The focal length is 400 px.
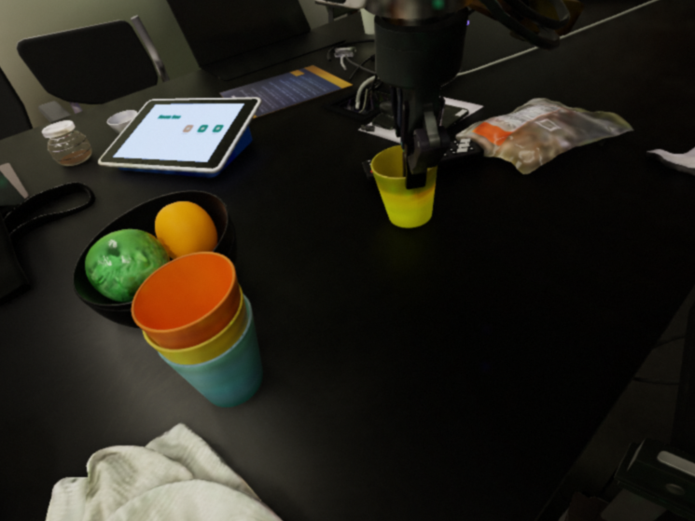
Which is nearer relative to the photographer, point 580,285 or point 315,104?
point 580,285

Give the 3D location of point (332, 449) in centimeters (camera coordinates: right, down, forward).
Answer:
(-1.3, 14.9, 32.3)

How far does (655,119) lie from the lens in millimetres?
650

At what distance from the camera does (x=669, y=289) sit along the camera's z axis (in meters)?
0.41

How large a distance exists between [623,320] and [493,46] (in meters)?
0.84

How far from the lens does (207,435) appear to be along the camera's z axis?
1.115 ft

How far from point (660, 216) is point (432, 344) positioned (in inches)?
12.79

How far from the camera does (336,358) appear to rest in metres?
0.38

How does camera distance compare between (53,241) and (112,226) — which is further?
(53,241)

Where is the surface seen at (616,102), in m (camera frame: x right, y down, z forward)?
(0.454, -0.269, 0.705)

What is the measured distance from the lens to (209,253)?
315mm

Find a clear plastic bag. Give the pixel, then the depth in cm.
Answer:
[512,140], 58.7 cm

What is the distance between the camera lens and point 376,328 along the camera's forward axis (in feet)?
1.33

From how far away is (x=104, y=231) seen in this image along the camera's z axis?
0.46 m

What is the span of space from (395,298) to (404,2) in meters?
0.27

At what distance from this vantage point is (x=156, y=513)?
0.26 metres

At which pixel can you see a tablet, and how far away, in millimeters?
(179,131), 705 millimeters

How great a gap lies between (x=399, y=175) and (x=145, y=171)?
468 millimetres

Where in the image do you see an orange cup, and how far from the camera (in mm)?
[204, 299], 344 mm

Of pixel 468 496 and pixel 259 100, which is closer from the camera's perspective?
pixel 468 496
